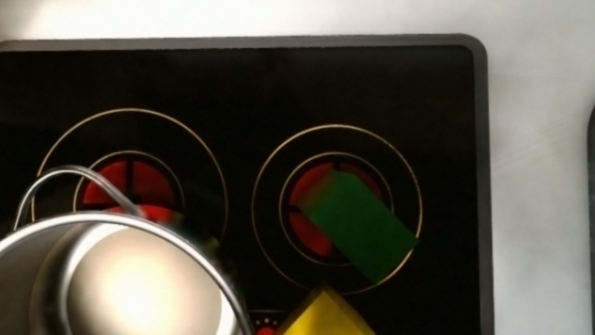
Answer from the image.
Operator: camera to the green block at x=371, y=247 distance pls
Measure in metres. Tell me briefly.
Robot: 0.127 meters.
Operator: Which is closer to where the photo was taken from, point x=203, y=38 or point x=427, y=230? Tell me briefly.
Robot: Point x=203, y=38 is the nearer one.
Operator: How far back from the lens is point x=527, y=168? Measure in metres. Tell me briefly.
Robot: Roughly 0.185 meters from the viewpoint.
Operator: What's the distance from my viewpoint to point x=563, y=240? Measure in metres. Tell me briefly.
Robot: The depth is 0.191 meters.
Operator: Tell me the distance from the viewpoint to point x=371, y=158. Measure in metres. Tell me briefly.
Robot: It's 0.164 meters away.
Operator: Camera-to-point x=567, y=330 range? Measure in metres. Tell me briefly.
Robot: Approximately 0.194 meters.
